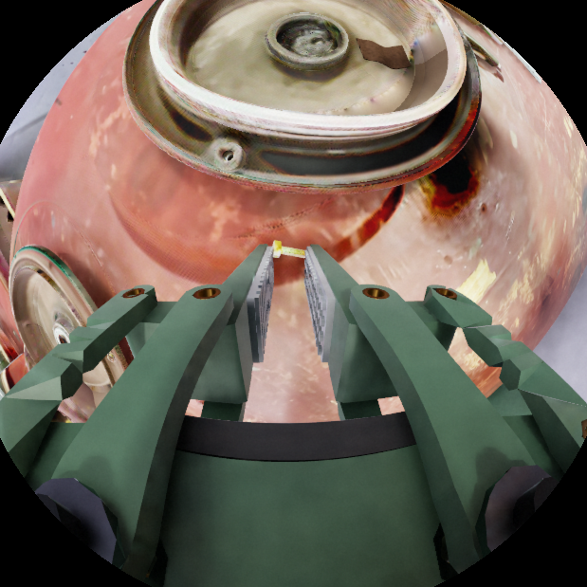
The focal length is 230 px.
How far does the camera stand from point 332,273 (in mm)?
73

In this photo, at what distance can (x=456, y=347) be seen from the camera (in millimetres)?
155

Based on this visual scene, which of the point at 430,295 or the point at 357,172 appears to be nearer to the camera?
the point at 430,295

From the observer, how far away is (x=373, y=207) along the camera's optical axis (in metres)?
0.113

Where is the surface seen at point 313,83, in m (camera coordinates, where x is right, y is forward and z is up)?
(0.010, 0.080, 0.108)

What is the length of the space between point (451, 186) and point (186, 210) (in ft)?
0.526

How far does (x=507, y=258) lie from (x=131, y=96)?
27.1 cm

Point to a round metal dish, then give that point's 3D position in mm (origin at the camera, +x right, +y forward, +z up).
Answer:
(218,104), at (-26, 55, 64)

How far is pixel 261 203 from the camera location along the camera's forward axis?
111 millimetres

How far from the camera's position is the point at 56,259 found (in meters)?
0.086

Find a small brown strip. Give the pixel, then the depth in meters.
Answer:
[382, 53], 0.068 meters

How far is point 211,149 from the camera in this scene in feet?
0.253

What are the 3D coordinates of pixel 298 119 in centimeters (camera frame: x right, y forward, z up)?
(0.2, 5.9, 5.7)

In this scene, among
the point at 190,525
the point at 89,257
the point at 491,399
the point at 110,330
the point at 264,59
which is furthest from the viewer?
the point at 491,399

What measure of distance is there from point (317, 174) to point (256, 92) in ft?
0.200

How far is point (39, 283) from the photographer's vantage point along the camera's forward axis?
0.363 feet

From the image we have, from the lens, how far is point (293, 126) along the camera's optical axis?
0.061 m

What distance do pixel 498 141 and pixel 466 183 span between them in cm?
5.8

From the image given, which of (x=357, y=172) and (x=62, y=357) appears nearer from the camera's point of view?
(x=62, y=357)
